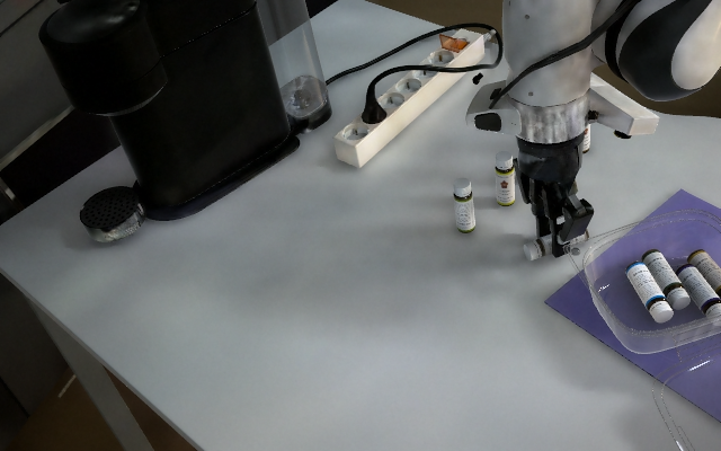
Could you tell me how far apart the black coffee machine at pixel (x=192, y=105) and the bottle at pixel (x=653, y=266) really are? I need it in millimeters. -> In the real scene, the black coffee machine at pixel (x=192, y=105) and the bottle at pixel (x=653, y=266) are separated by 623 millimetres, point to point.
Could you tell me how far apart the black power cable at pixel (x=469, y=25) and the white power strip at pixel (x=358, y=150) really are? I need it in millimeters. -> In the real scene, the black power cable at pixel (x=469, y=25) and the white power strip at pixel (x=358, y=150) are separated by 365 millimetres, point to point.
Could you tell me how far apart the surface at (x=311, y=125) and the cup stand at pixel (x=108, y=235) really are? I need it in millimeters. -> In the real scene, the surface at (x=311, y=125) and the cup stand at pixel (x=108, y=235) are separated by 345 millimetres, point to point.
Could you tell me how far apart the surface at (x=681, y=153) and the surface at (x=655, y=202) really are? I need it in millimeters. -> In the real scene, the surface at (x=681, y=153) and the surface at (x=655, y=202) are separated by 104 millimetres, point to point.
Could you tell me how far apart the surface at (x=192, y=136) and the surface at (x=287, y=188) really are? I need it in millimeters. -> In the real scene, the surface at (x=192, y=136) and the surface at (x=287, y=188) are separated by 154 millimetres, point to point.
